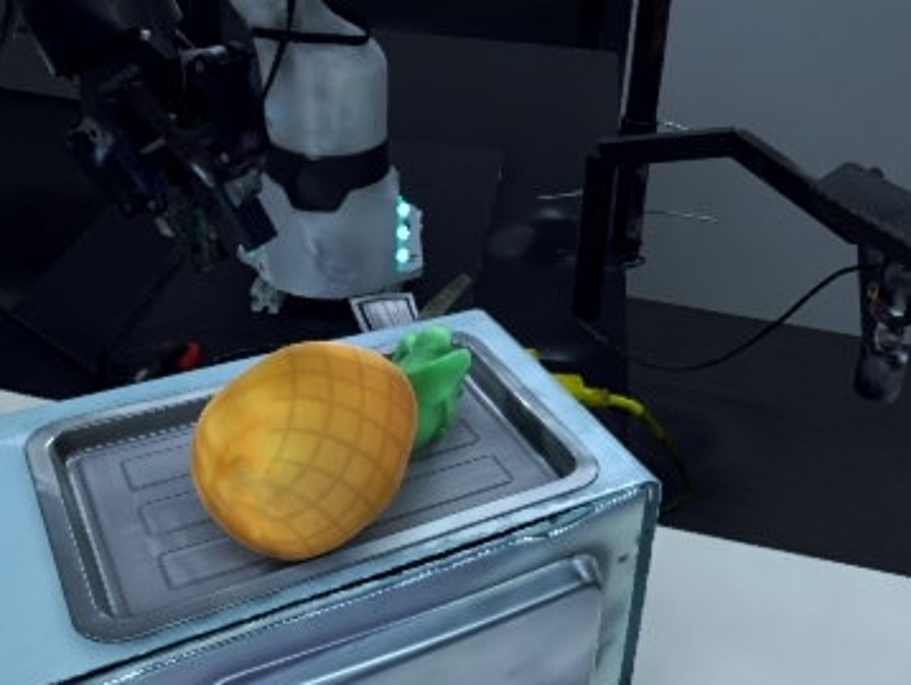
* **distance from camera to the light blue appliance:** 45.7 cm
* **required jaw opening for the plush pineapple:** 7.7 cm
